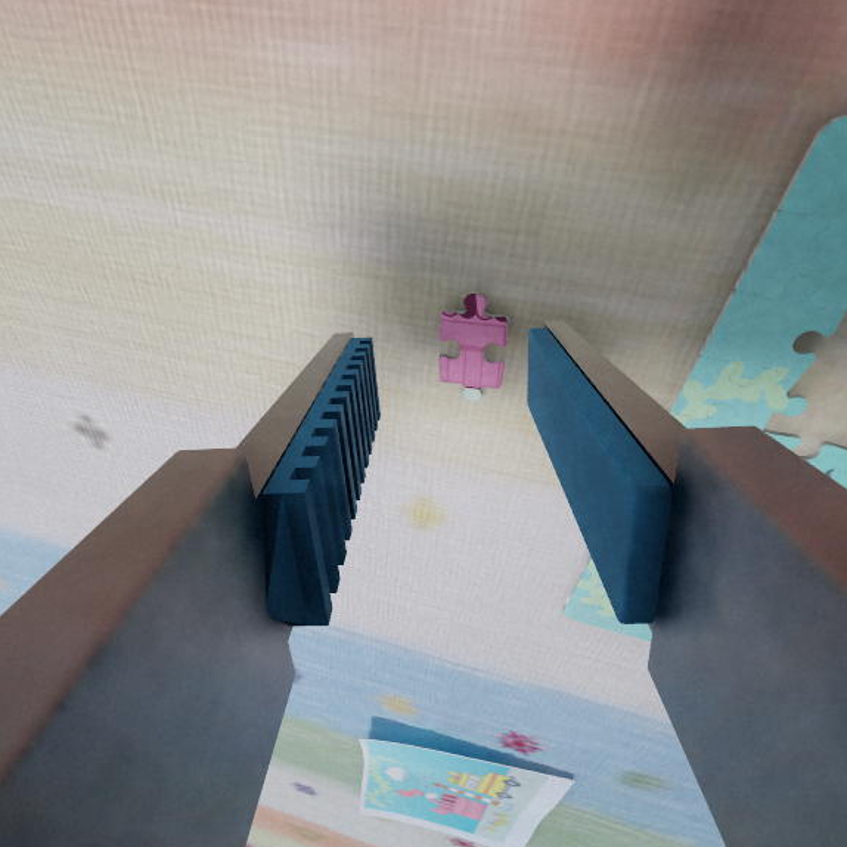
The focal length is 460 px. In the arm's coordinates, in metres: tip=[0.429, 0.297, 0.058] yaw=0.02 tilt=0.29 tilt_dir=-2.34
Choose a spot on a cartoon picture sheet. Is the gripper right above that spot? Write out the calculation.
Cartoon picture sheet: at (518, 801)
Spot straight below the gripper: (466, 320)
Offset right in the picture ≈ 0.024 m
Offset up in the picture ≈ -0.299 m
Picture right, in the arm's axes = (cos(yaw), sin(yaw)) = (cos(0.02), sin(0.02)) = (1.000, 0.020)
Picture up, in the arm's axes = (-sin(yaw), cos(yaw)) = (-0.020, 1.000)
Move = offset right × picture right + offset up × picture up = 0.024 × (1.000, 0.020) + (-0.299) × (-0.020, 1.000) = (0.030, -0.299) m
Goal = tip + move = (0.429, 0.297) + (0.030, -0.299) = (0.459, -0.002) m
Length of the move = √(0.030² + (-0.299)²) = 0.301 m
Lined up (within 0.02 m)? 0.301 ≥ 0.02, so no
